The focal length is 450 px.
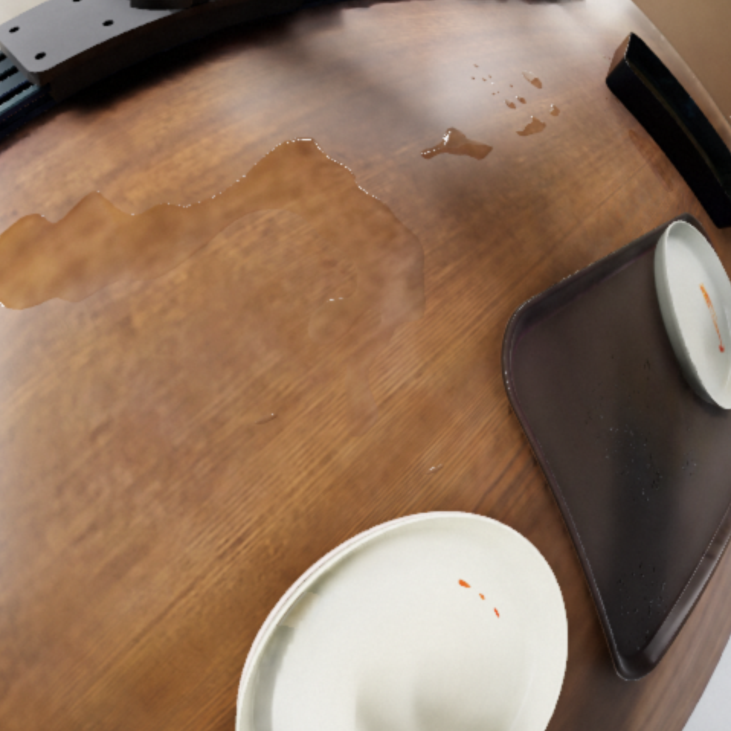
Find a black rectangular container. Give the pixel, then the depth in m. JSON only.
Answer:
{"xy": [690, 124], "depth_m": 0.503}

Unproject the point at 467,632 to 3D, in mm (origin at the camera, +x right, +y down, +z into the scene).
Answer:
(54, 134, 197)

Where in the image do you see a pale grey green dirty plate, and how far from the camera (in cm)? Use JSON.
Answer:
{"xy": [693, 309], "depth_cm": 36.3}

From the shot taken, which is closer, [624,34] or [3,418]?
[3,418]

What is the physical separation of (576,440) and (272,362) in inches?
7.47

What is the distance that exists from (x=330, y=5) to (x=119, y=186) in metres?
0.23

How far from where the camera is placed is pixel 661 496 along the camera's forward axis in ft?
0.96

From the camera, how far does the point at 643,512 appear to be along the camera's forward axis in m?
0.28

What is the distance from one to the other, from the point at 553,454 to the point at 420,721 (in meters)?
0.17

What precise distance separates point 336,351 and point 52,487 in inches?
5.58

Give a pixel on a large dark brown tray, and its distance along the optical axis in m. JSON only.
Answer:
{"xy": [597, 334], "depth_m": 0.289}

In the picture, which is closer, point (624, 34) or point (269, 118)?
point (269, 118)

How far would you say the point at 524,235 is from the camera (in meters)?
0.28

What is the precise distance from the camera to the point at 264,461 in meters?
0.19

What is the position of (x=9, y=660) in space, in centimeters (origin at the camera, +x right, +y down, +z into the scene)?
(-15.7, 12.0, 12.1)

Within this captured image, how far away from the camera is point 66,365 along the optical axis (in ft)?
0.54

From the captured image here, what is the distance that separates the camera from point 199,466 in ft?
0.58

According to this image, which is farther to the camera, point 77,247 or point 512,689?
point 512,689

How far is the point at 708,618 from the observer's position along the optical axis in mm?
313

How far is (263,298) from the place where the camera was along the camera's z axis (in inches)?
8.05
